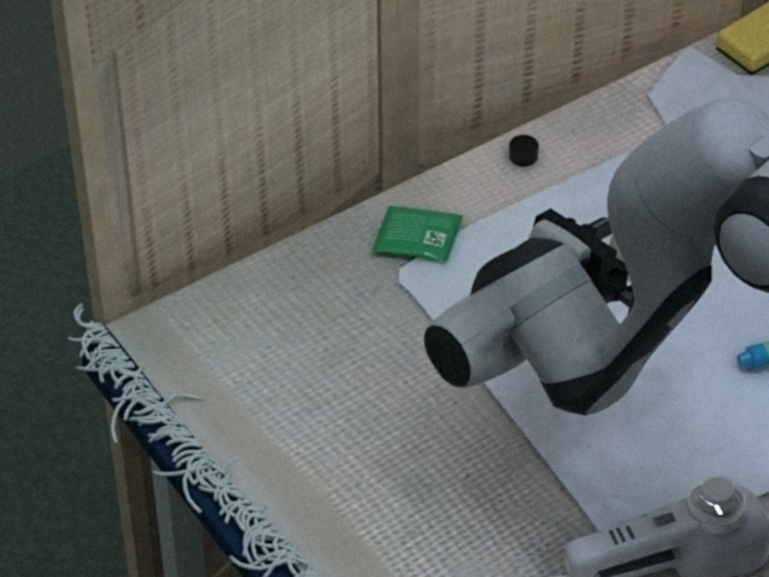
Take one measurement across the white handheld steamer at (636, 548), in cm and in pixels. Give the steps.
True span ≈ 21.2 cm
Edges: (567, 567), (765, 513)
Span in the image = √((765 − 567)² + (567 − 513)²) = 205 px
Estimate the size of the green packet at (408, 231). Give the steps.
True span ≈ 9.1 cm
Edges: (380, 227), (455, 238)
Span in the image = √((455 − 380)² + (238 − 227)²) = 76 px
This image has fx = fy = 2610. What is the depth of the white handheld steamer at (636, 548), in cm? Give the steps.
Depth = focal length × true span ÷ span in the image = 2610 × 21.2 ÷ 205 = 269.9 cm
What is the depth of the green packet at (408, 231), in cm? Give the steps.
Depth = focal length × true span ÷ span in the image = 2610 × 9.1 ÷ 76 = 312.5 cm
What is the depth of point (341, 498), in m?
2.78
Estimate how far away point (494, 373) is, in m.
2.62
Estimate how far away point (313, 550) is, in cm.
273.7
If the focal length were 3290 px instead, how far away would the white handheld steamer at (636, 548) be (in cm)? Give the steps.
Depth = focal length × true span ÷ span in the image = 3290 × 21.2 ÷ 205 = 340.2 cm
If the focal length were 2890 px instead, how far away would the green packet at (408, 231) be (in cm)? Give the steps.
Depth = focal length × true span ÷ span in the image = 2890 × 9.1 ÷ 76 = 346.0 cm
